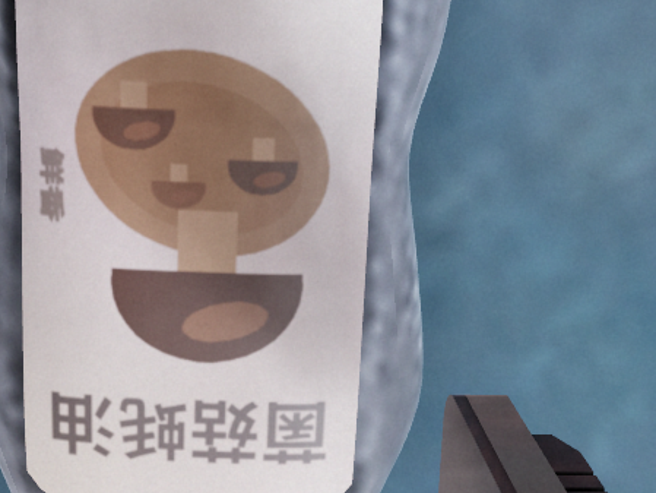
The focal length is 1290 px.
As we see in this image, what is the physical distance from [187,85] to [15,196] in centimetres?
2.9

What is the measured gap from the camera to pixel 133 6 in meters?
0.163

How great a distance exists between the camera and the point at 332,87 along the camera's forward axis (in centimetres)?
16.8

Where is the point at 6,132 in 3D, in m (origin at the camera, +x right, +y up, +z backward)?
(-0.043, 0.015, -0.173)

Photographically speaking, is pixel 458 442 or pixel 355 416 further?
pixel 355 416

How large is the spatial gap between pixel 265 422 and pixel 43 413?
0.103 ft

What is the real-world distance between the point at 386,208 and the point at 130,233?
3.5 centimetres

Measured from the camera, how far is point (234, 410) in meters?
0.178

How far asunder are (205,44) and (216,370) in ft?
0.145

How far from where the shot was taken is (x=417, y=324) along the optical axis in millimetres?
187

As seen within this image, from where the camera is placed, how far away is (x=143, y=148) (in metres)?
0.168

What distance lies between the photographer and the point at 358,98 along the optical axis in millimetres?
169

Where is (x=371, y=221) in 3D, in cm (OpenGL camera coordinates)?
(0.6, 0.3, -17.6)

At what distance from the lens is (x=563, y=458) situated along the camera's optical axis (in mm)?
145

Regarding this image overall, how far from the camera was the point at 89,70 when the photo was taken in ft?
0.543

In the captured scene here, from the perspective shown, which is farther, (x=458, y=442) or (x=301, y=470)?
(x=301, y=470)

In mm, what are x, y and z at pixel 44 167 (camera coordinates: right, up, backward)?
(-38, 11, -170)

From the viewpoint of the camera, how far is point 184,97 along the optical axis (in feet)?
0.545

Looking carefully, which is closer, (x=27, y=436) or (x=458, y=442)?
(x=458, y=442)

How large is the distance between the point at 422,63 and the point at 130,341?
0.054 m

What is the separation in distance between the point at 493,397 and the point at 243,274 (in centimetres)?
4.0
